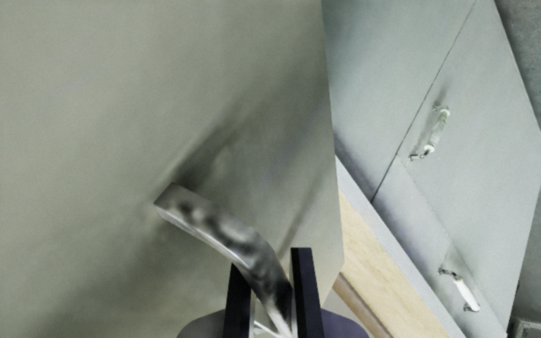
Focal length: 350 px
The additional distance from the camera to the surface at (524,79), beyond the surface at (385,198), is 0.547 metres.
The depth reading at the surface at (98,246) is 0.080 metres.
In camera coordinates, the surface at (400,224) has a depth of 0.586 metres.
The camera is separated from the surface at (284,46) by 0.120 metres.
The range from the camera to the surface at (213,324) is 0.096 metres.
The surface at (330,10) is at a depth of 0.504 metres.
